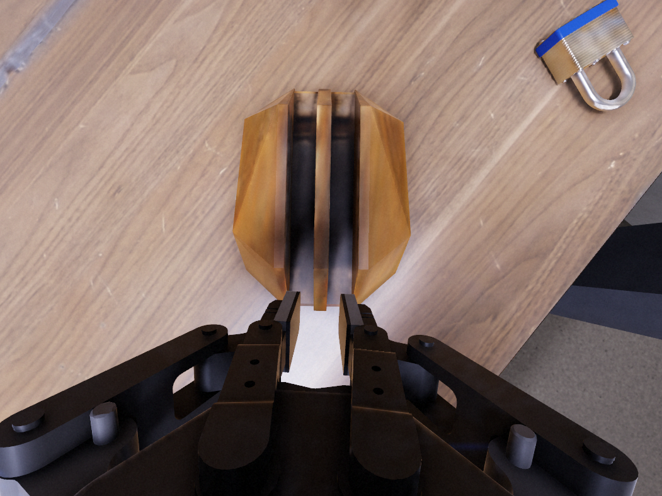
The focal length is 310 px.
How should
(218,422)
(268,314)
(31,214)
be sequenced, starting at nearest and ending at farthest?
1. (218,422)
2. (268,314)
3. (31,214)

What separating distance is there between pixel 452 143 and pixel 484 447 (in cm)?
23.0

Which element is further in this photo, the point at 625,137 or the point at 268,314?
the point at 625,137

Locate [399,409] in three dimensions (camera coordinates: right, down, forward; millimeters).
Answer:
(15, 35, 66)

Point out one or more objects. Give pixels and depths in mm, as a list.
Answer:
- brown wooden block holder (341, 217): 240 mm

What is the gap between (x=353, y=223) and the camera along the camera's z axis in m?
0.24

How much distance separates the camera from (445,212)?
253 mm

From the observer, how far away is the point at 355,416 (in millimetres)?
60

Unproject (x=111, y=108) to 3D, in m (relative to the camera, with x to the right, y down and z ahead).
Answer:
(-0.180, -0.115, 0.247)

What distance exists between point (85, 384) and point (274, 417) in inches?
1.92

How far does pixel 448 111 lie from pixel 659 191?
1157 mm

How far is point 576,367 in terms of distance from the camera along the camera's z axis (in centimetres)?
113.0

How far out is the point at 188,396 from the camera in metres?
0.10

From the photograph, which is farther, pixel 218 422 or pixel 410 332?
pixel 410 332

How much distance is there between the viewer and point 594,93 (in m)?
0.24

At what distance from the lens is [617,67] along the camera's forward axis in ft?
0.82

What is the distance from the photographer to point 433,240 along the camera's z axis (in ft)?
0.83

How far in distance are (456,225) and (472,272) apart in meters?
0.04
